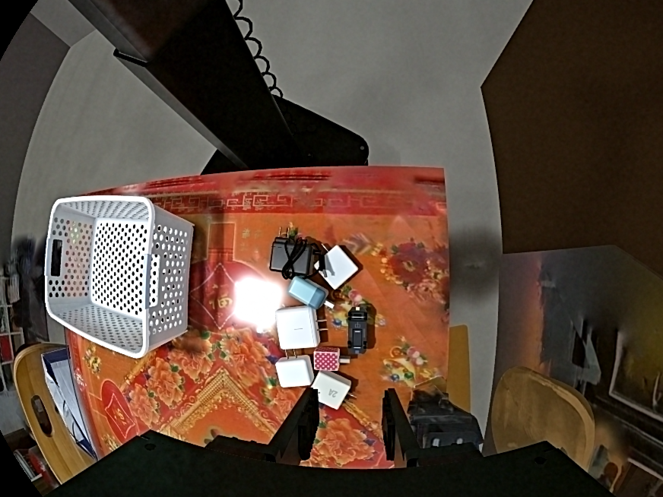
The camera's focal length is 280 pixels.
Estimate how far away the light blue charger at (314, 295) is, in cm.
37.1
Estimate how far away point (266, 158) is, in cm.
60.8
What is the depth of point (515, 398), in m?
0.48
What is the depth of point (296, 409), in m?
0.13
